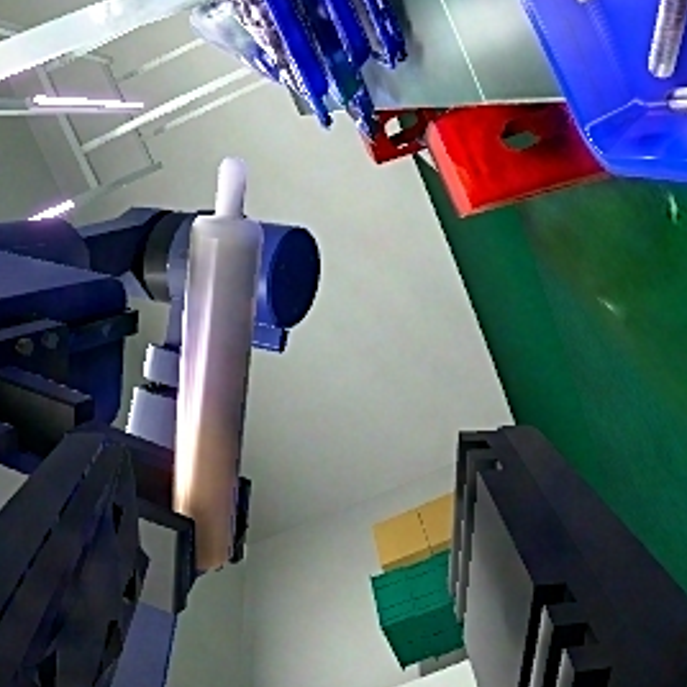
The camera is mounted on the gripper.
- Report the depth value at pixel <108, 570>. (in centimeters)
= 5.5
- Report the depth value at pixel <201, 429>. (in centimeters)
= 11.2
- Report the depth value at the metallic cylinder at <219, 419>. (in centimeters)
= 11.2
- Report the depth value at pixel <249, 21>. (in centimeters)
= 78.0
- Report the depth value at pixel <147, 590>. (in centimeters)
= 11.4
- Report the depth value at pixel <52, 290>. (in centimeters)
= 18.1
